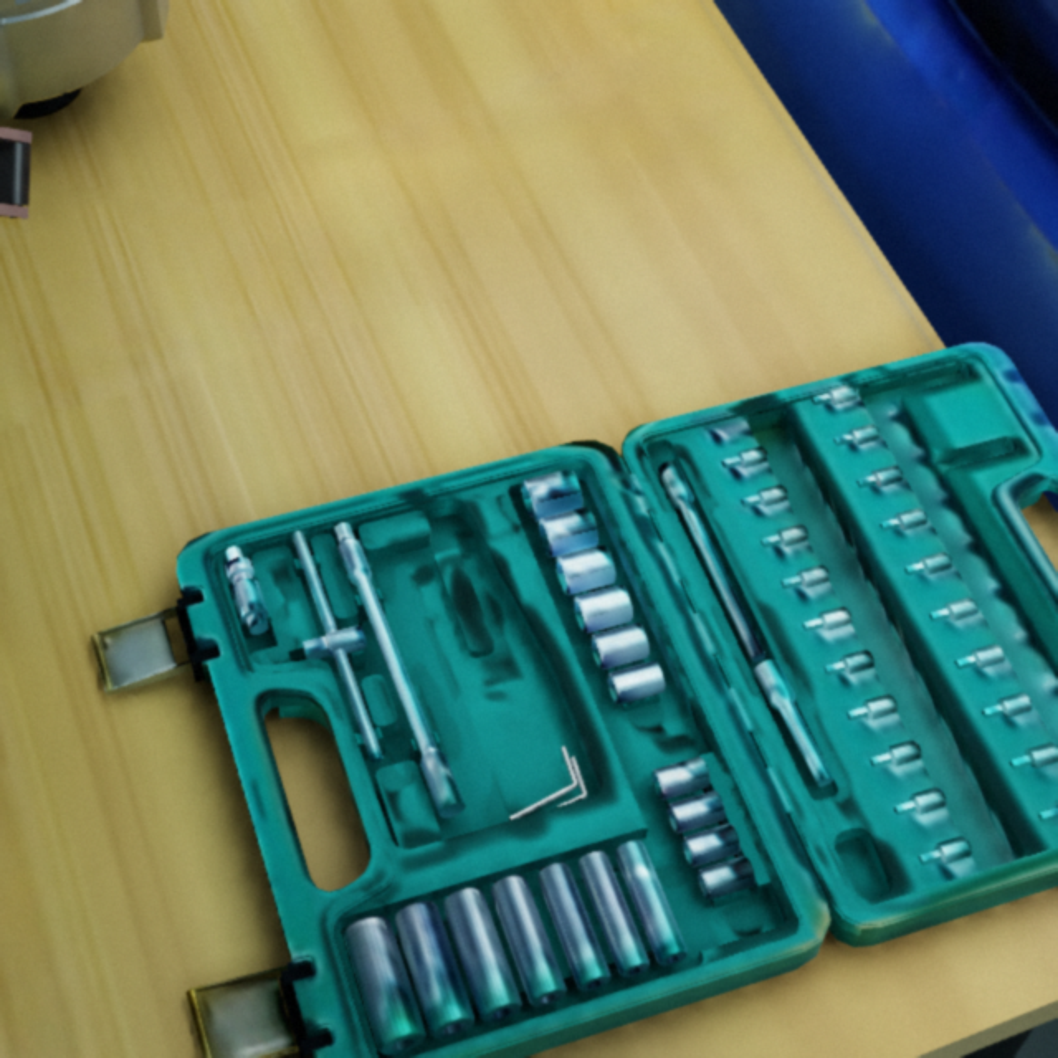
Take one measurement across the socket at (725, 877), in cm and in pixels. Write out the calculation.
Actual span ≈ 2.2 cm
Opposite edges: (699, 885), (753, 869)
Span in pixels = √((753 − 699)² + (885 − 869)²) = 56 px
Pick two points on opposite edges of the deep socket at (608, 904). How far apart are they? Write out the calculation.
Actual span ≈ 4.9 cm
Opposite edges: (588, 853), (637, 975)
Span in pixels = √((637 − 588)² + (975 − 853)²) = 131 px
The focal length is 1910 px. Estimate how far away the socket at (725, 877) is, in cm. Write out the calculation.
Depth = focal length × actual span / span in pixels = 1910 × 2.2 / 56 = 75.0 cm
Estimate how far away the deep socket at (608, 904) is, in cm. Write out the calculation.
Depth = focal length × actual span / span in pixels = 1910 × 4.9 / 131 = 71.4 cm
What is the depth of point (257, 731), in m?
0.753
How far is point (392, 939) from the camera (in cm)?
70.2
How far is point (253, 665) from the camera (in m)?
0.775
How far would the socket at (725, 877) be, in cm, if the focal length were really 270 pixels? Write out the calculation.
Depth = focal length × actual span / span in pixels = 270 × 2.2 / 56 = 10.6 cm
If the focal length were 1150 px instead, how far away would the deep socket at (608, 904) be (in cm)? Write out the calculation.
Depth = focal length × actual span / span in pixels = 1150 × 4.9 / 131 = 43.0 cm
